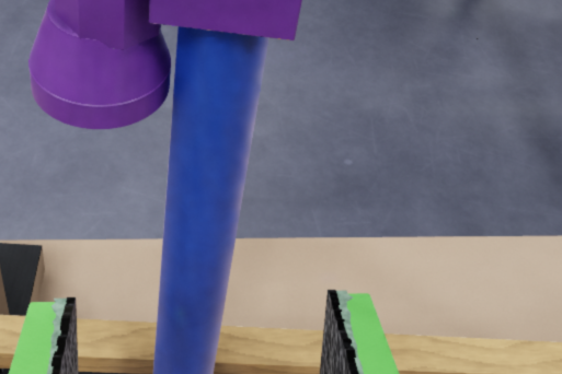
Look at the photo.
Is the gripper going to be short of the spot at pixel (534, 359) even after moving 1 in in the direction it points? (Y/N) Y
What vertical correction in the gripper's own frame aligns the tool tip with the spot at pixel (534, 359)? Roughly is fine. The gripper should go 7 cm down.
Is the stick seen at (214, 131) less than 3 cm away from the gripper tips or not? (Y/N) N
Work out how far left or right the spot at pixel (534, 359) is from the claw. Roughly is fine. From here, 10 cm to the right.
